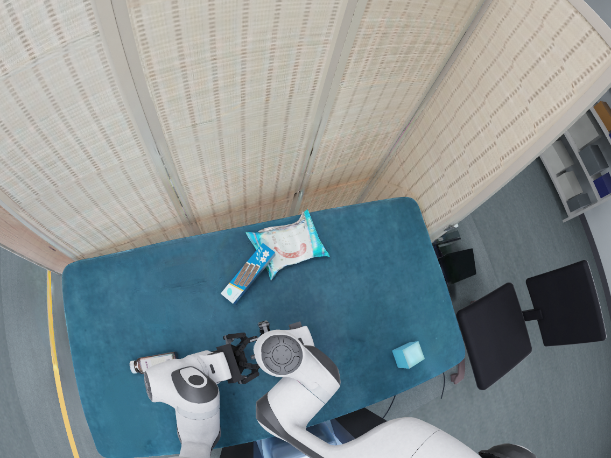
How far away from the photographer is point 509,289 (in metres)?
1.42

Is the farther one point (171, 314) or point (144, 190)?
point (171, 314)

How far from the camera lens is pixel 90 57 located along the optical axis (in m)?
0.39

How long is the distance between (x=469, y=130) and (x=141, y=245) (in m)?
1.25

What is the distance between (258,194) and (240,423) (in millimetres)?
829

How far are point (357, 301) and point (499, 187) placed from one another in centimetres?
58.6

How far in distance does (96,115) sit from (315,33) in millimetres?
510

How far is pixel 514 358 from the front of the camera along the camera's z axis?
1.28 m

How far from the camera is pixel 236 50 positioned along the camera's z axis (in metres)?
0.54

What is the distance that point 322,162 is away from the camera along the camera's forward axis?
115.5cm

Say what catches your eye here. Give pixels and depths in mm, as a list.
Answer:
- office chair [576, 296]: 1034 mm
- blue cookie box [232, 293]: 875 mm
- light blue cube [408, 354]: 871 mm

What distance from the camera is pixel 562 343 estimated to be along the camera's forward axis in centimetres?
111.9

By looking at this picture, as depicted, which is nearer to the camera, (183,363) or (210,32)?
(210,32)

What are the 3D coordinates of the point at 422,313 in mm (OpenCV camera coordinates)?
(425, 305, 1001)

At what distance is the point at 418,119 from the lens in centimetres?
111.3

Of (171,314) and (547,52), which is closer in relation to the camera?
(547,52)

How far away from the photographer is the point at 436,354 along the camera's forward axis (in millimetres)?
954

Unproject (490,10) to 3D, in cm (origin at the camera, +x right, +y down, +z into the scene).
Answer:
(55.6, -67.2, 61.5)
